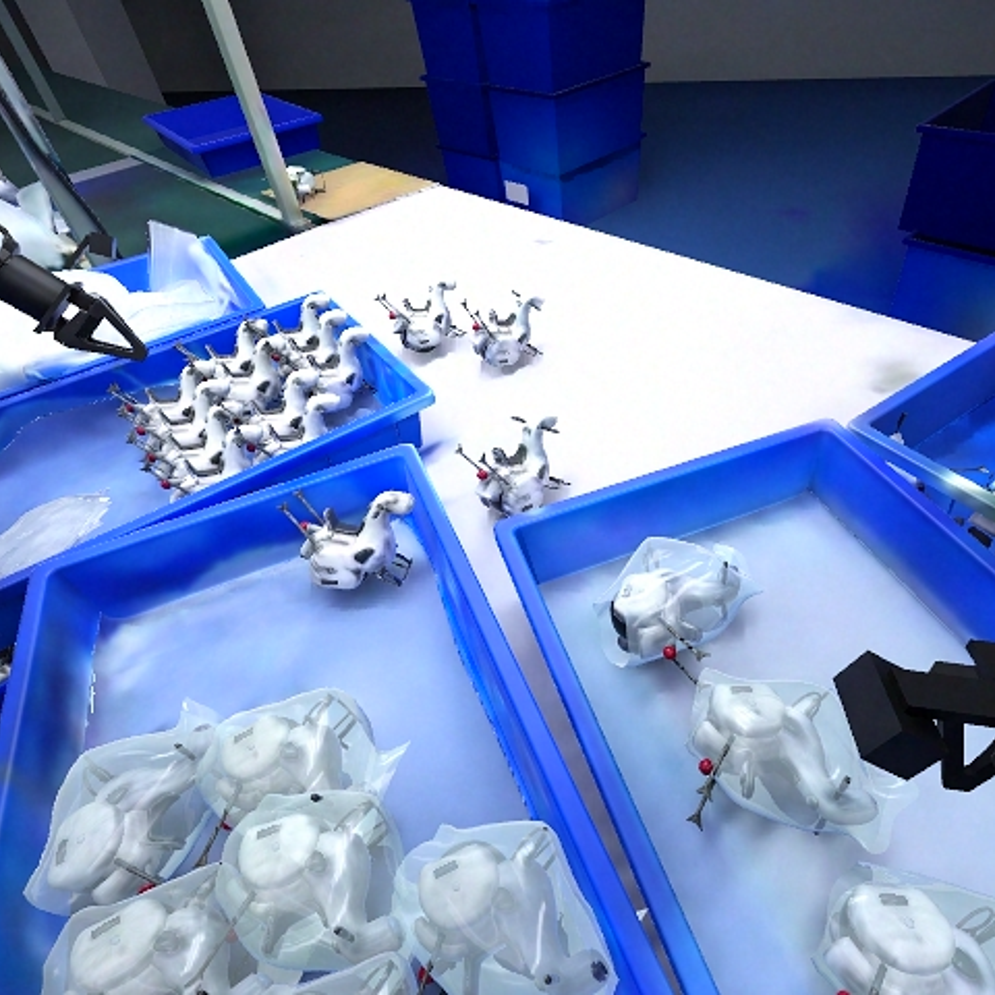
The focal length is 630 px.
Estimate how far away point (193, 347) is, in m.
0.907
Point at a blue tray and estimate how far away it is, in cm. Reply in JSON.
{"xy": [558, 531], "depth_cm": 60.7}
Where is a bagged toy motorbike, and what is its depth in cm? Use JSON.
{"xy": [461, 929], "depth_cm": 37.3}
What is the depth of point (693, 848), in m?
0.455
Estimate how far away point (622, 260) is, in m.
1.171
